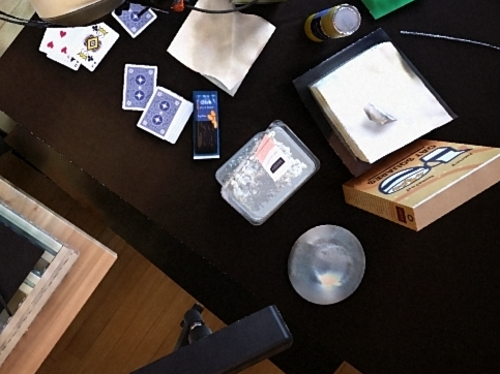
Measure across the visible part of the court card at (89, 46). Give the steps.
Actual size ≈ 9.0 cm
Opposite edges: (78, 61), (106, 25)
Size in the image = √((106 − 78)² + (61 − 25)²) = 46 px
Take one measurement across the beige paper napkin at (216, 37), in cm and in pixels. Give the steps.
Actual size ≈ 16.1 cm
Opposite edges: (186, 19), (254, 61)
Size in the image = √((254 − 186)² + (61 − 19)²) = 80 px
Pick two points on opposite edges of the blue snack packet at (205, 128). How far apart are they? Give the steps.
Actual size ≈ 13.4 cm
Opposite edges: (204, 91), (206, 157)
Size in the image = √((206 − 204)² + (157 − 91)²) = 66 px
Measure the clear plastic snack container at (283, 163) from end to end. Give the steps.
Actual size ≈ 18.5 cm
Opposite edges: (231, 205), (300, 139)
Size in the image = √((300 − 231)² + (205 − 139)²) = 95 px
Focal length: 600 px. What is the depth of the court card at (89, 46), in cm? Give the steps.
Depth = focal length × actual size / size in the image = 600 × 9.0 / 46 = 117.4 cm
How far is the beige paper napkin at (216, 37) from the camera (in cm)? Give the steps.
Depth = focal length × actual size / size in the image = 600 × 16.1 / 80 = 120.8 cm
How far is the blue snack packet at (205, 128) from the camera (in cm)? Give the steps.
Depth = focal length × actual size / size in the image = 600 × 13.4 / 66 = 121.8 cm
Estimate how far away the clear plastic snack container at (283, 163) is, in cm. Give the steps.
Depth = focal length × actual size / size in the image = 600 × 18.5 / 95 = 116.8 cm
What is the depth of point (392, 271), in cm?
127.7
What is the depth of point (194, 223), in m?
1.216
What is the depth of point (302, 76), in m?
1.184
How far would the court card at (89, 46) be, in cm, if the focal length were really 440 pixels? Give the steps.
Depth = focal length × actual size / size in the image = 440 × 9.0 / 46 = 86.1 cm
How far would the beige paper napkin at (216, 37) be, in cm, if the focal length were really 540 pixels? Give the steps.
Depth = focal length × actual size / size in the image = 540 × 16.1 / 80 = 108.7 cm
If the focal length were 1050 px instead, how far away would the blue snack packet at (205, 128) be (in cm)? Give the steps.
Depth = focal length × actual size / size in the image = 1050 × 13.4 / 66 = 213.2 cm
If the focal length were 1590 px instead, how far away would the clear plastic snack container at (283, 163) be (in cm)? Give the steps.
Depth = focal length × actual size / size in the image = 1590 × 18.5 / 95 = 309.6 cm
